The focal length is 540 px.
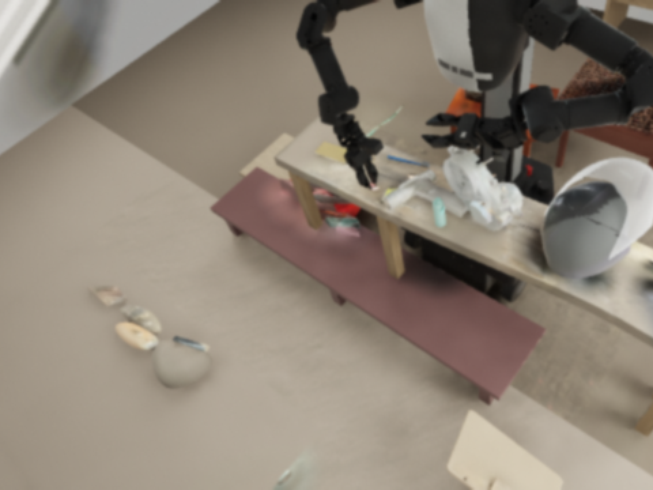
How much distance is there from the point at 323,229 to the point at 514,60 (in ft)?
4.020

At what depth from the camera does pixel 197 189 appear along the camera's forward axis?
3.146 metres

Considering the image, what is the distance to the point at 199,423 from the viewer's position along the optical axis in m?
2.298

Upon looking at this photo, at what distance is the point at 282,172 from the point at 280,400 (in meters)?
1.236

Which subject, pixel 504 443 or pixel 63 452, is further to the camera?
pixel 63 452

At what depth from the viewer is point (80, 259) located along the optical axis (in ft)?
9.876

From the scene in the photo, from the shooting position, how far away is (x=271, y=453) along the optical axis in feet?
7.075

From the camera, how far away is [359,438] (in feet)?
6.933

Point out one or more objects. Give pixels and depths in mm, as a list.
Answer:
- yellow rounded slab (338,153): 2101 mm
- grey metal machine housing (497,211): 1634 mm
- grey helmet (599,218): 1407 mm

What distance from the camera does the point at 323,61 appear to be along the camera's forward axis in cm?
170.1

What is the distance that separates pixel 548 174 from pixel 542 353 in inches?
30.33

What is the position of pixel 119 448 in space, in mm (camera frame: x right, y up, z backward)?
(-861, -847, -2313)

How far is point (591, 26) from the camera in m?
1.284

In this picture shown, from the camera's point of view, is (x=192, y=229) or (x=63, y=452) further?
(x=192, y=229)

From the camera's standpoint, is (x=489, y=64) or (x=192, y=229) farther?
(x=192, y=229)

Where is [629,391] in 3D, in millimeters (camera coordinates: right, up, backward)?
(1154, -558, -1991)

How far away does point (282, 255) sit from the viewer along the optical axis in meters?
2.479

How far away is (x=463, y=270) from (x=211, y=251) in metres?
1.311
